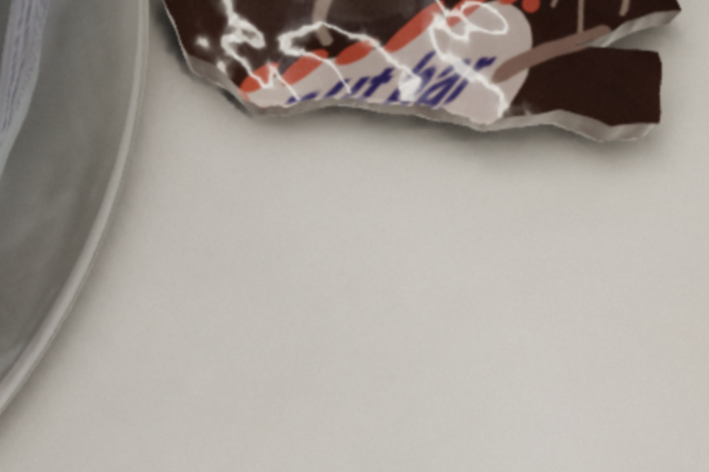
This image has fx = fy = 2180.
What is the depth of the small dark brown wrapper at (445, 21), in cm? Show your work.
Actual size ≈ 7.5 cm
Endpoints: (163, 1), (622, 35)
Size in pixels = √((622 − 163)² + (35 − 1)²) = 460 px
Distance = focal length × actual size ÷ size in pixels = 2180 × 7.5 ÷ 460 = 35.5 cm
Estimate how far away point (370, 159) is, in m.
0.357
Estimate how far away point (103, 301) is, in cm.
34.2
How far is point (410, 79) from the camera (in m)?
0.349
